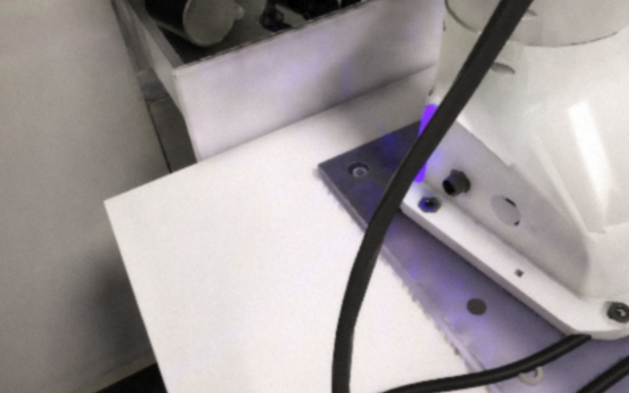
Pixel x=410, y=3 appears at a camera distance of 522 mm.
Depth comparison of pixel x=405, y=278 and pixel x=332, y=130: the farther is pixel x=332, y=130.
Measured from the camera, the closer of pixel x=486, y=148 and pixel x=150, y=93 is pixel x=486, y=148.
